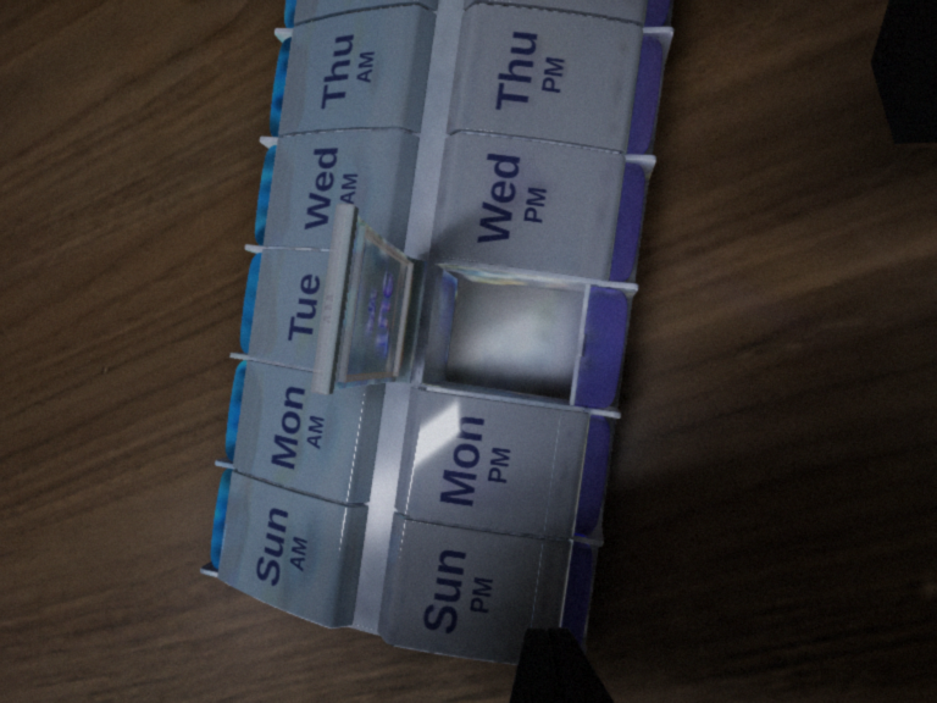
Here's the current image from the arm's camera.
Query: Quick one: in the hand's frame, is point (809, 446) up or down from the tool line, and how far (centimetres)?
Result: It's 1.7 cm up in the gripper's frame.
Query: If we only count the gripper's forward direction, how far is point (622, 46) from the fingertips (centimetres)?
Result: 7.8 cm ahead.
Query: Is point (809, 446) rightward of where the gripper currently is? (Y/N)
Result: Y
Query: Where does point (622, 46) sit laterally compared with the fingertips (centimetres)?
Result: Close to 2.3 cm right.
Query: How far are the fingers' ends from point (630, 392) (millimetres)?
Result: 68 mm, roughly.
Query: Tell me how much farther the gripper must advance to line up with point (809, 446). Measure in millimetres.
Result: It's 42 mm.
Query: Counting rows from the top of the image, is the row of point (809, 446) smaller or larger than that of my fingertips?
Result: The row number is smaller for point (809, 446).
